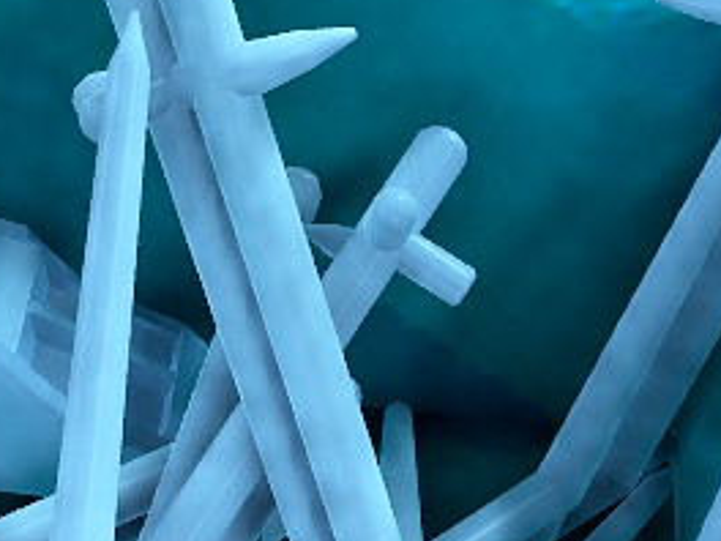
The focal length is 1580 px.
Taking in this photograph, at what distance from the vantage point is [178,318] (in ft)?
0.663

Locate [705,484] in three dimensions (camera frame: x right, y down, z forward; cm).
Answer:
(4.2, 2.6, 19.3)

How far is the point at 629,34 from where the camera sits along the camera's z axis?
0.526 ft

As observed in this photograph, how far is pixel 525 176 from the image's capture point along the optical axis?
0.582 feet

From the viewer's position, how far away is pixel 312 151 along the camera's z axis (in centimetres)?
17.7

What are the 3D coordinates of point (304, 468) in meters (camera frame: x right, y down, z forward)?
(-0.005, 0.018, 0.147)

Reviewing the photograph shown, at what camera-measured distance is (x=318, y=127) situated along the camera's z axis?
174 mm

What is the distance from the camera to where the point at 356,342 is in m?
0.203

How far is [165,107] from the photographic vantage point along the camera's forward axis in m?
0.136

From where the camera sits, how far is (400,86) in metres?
0.168

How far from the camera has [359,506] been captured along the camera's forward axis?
0.466 ft
